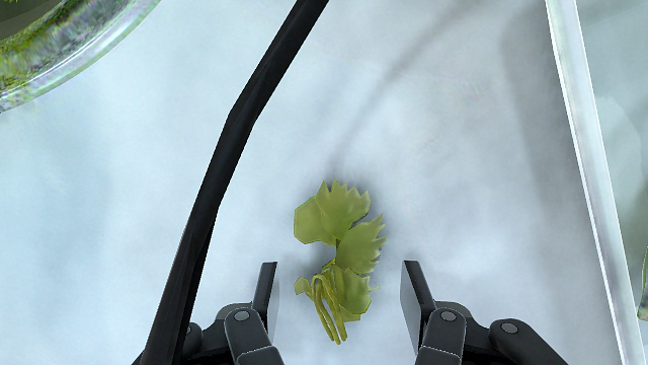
Pointing the TCP at the spot at pixel x=341, y=212 means moving it in the image up.
In the gripper's camera frame, the direction toward the green herb sprig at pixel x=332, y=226 is up.
In the pointing direction, the distance still to close between the jaws and the green herb sprig is 1.0 cm.
Aligning the fingers with the spot at pixel x=45, y=38, as seen in the wrist camera, takes a vertical move of 10.2 cm up.
